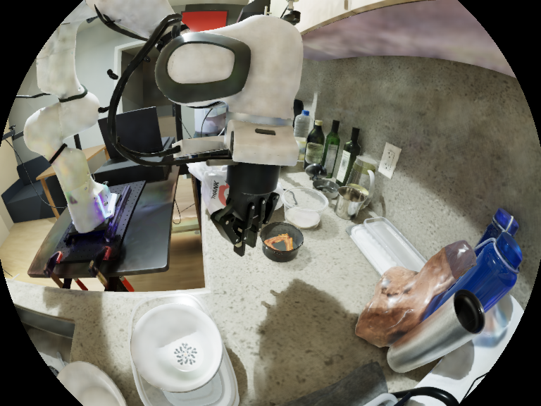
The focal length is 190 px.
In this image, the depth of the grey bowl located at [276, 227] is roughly 0.501 metres.
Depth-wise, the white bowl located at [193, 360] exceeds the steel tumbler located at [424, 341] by 0.061 metres.
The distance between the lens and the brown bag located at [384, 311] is 0.283 metres.
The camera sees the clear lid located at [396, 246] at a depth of 0.483 metres.
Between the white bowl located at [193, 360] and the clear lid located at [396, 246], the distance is 0.591 metres.
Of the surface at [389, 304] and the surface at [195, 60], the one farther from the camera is the surface at [389, 304].
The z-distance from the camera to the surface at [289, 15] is 0.237 metres.
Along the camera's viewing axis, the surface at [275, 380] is 0.213 metres out.
